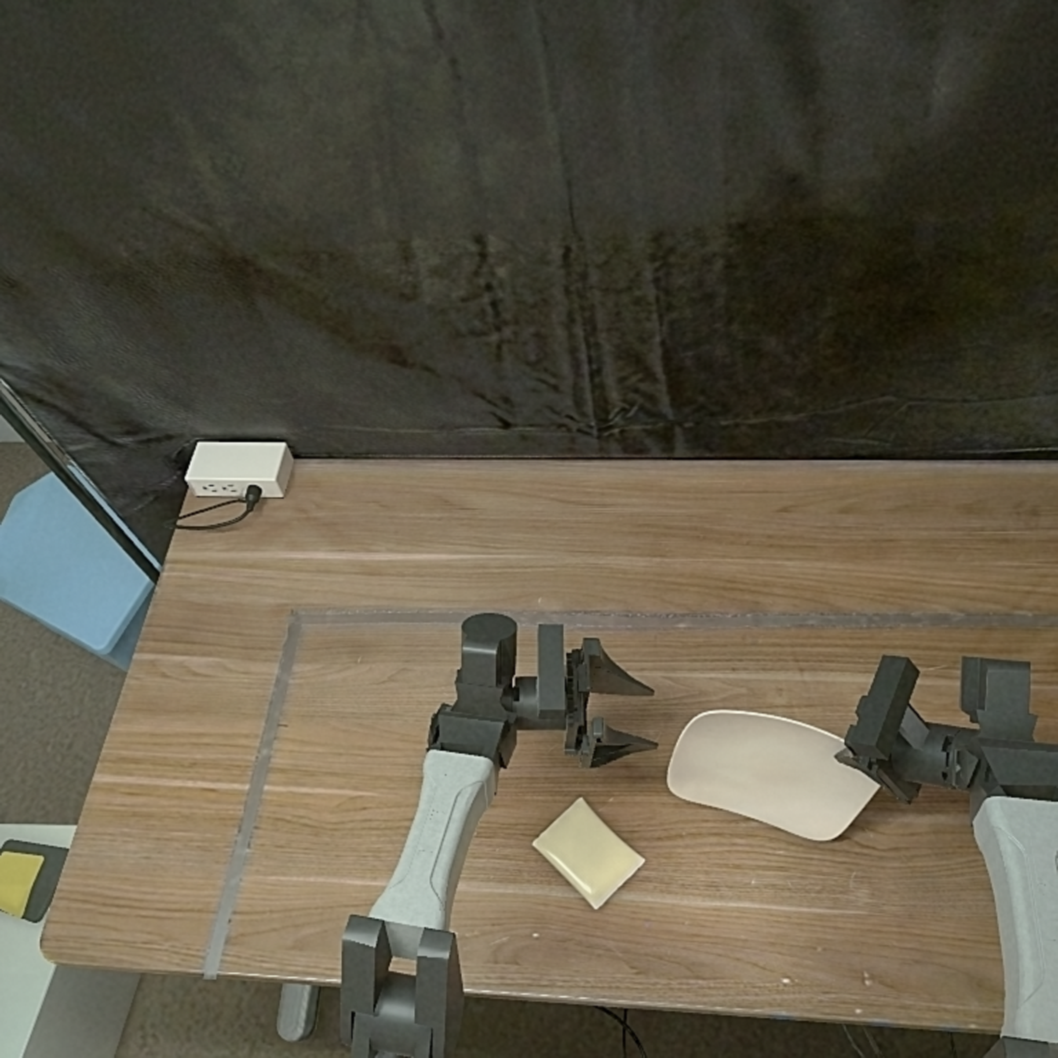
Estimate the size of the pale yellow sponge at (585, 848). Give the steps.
True size ~ 10.5 cm
Edges: (556, 819), (621, 885)
Size in the image = sqrt((621 - 556)**2 + (885 - 819)**2) = 93 px
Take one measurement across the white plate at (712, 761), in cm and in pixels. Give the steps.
True size ~ 21.3 cm
Edges: (677, 739), (868, 801)
Size in the image = sqrt((868 - 677)**2 + (801 - 739)**2) = 201 px
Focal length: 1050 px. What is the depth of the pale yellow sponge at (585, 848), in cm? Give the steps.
Depth = focal length * true size / size in the image = 1050 * 10.5 / 93 = 118.5 cm
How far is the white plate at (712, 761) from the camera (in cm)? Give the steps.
Depth = focal length * true size / size in the image = 1050 * 21.3 / 201 = 111.3 cm
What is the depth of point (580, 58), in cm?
101.6
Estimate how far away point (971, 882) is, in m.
1.16
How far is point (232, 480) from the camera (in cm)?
152.5
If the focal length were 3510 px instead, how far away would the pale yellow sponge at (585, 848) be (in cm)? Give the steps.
Depth = focal length * true size / size in the image = 3510 * 10.5 / 93 = 396.3 cm
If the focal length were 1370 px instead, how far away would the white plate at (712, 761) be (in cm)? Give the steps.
Depth = focal length * true size / size in the image = 1370 * 21.3 / 201 = 145.2 cm
